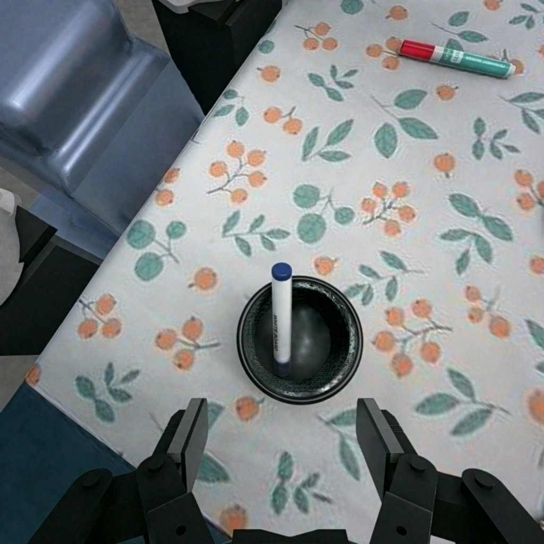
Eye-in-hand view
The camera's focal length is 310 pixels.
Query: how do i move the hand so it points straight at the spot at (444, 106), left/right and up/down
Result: Right by 208 mm; up by 226 mm.
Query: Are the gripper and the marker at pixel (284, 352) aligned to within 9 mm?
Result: No.
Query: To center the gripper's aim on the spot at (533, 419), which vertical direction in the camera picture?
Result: Down.
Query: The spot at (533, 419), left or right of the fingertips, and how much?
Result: Right by 246 mm.
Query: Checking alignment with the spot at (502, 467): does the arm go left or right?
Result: Right.
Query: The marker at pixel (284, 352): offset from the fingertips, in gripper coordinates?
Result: Right by 6 mm; down by 22 mm; forward by 115 mm.
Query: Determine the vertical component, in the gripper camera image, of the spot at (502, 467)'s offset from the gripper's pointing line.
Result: Down by 136 mm.
